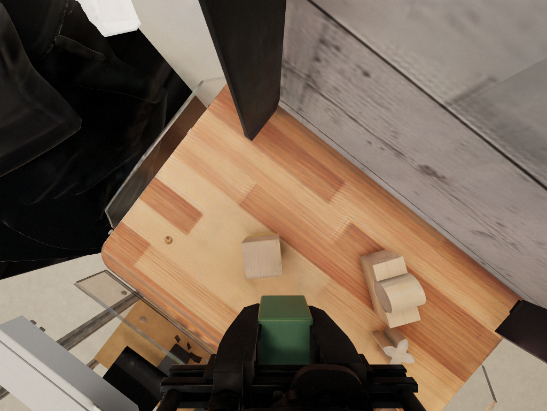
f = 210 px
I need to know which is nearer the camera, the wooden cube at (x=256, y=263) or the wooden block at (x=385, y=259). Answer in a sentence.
Of the wooden cube at (x=256, y=263) and the wooden block at (x=385, y=259), the shallower in depth is the wooden cube.

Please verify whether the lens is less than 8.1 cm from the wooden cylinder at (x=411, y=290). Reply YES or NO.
NO.

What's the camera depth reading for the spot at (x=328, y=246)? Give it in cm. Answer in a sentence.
In this image, the depth of the spot at (x=328, y=246) is roughly 21.7 cm.

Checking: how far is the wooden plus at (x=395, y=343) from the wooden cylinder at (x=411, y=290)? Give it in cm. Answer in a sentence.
The distance from the wooden plus at (x=395, y=343) to the wooden cylinder at (x=411, y=290) is 6.5 cm.

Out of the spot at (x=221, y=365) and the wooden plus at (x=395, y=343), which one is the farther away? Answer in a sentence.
Of the spot at (x=221, y=365) and the wooden plus at (x=395, y=343), the one sitting further away is the wooden plus at (x=395, y=343).

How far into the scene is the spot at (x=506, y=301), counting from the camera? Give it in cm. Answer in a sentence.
From the lens, the spot at (x=506, y=301) is about 21.7 cm away.

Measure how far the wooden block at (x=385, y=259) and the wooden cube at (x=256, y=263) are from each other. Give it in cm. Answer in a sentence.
A straight line from the wooden block at (x=385, y=259) to the wooden cube at (x=256, y=263) would be 12.1 cm long.

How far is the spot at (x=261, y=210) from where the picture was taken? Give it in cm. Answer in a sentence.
The spot at (x=261, y=210) has a depth from the camera of 21.7 cm.

